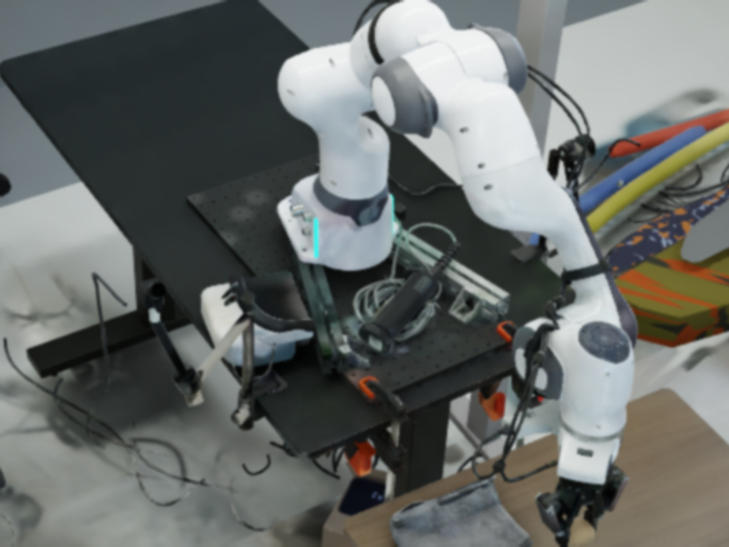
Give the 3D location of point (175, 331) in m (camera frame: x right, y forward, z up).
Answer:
(-0.437, 3.732, -0.135)

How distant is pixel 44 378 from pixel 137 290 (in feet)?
0.932

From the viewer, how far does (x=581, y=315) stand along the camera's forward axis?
2.145 metres

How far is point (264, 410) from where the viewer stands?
2.471 m

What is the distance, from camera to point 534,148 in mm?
2092

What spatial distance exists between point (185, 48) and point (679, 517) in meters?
1.435

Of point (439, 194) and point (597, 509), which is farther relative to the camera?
point (439, 194)

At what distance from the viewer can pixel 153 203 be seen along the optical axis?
2.853 metres

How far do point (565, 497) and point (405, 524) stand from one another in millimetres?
280

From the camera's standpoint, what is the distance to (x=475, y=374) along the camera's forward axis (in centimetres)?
254.9

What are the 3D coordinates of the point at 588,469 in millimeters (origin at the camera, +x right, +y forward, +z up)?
(290, 2076, -254)

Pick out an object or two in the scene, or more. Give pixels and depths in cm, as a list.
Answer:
- black handheld controller (409, 305): 256.7 cm

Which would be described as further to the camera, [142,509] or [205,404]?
[205,404]

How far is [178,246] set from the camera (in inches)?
108.73

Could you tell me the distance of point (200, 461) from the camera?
11.233ft

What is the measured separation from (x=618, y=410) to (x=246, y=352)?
0.606m

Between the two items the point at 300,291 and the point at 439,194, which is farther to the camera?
the point at 439,194

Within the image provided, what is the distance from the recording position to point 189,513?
10.866 feet
